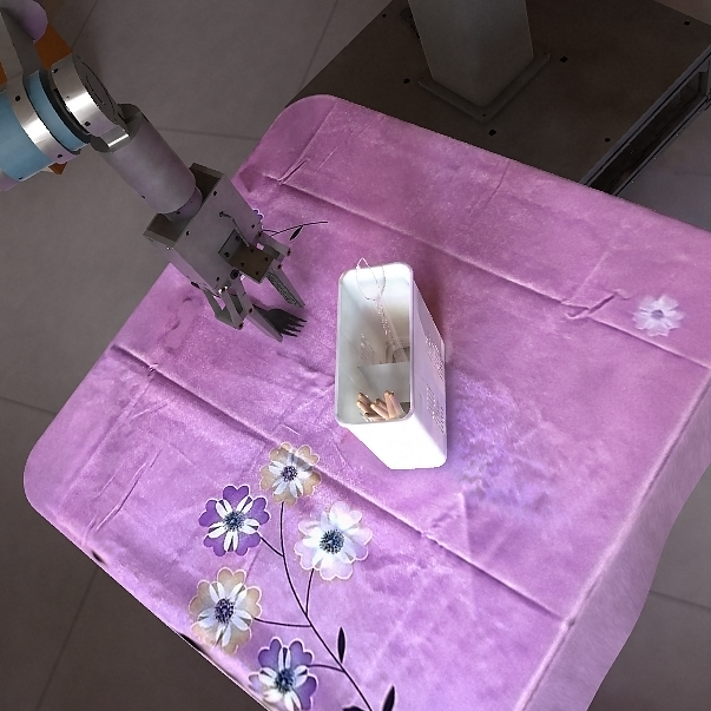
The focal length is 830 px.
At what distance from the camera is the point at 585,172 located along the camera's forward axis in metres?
1.37

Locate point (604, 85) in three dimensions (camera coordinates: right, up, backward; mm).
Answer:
(429, 465, -1427)

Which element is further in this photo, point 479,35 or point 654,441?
point 479,35

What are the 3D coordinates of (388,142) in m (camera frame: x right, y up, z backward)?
(0.040, 0.258, -0.998)

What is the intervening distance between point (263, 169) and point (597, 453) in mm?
541

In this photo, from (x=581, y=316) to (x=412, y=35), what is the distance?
3.189 ft

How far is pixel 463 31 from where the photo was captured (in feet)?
4.30

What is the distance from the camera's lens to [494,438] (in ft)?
2.66

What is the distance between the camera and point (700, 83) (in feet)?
4.96

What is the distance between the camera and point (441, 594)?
2.515 feet

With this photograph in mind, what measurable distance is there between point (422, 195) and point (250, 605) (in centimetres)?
48.7

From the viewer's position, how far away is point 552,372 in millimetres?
821

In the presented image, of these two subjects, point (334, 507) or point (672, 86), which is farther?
point (672, 86)

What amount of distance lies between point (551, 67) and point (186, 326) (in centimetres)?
88.1

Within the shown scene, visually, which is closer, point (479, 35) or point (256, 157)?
point (256, 157)

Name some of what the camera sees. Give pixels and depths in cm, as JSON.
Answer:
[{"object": "clear plastic spoon", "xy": [373, 290], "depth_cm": 73.1}]

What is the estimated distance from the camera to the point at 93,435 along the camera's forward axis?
0.95 metres

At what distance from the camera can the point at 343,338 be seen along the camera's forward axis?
0.73m
